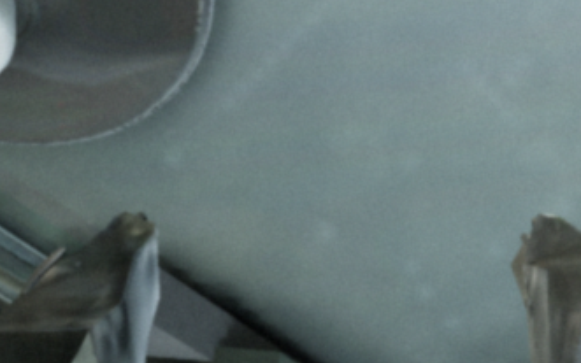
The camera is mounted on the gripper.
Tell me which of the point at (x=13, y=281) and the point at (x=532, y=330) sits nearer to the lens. The point at (x=532, y=330)
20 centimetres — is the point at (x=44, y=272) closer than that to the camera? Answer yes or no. Yes
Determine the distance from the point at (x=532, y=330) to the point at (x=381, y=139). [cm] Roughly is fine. 15 centimetres
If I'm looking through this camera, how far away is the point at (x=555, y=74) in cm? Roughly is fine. 25 centimetres
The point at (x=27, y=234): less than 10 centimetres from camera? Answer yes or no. No
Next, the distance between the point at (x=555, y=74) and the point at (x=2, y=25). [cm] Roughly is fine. 14 centimetres
